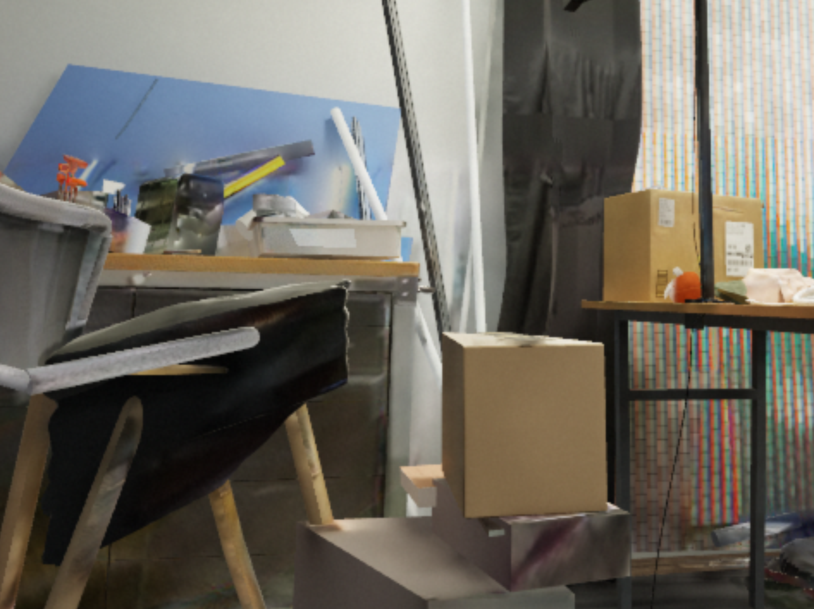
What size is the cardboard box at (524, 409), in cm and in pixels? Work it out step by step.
Physical span ≈ 27.0 cm
Opposite edges: (524, 335), (524, 515)
Span in pixels = 515 − 335 = 180 px
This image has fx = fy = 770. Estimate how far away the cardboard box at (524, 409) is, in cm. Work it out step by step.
Distance from the camera = focal length × physical span ÷ span in pixels = 770 × 27.0 ÷ 180 = 115.5 cm
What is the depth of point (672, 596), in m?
2.300
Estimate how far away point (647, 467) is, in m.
2.545
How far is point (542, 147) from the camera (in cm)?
250.3
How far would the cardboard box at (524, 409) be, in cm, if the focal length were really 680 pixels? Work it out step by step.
Distance from the camera = focal length × physical span ÷ span in pixels = 680 × 27.0 ÷ 180 = 102.0 cm
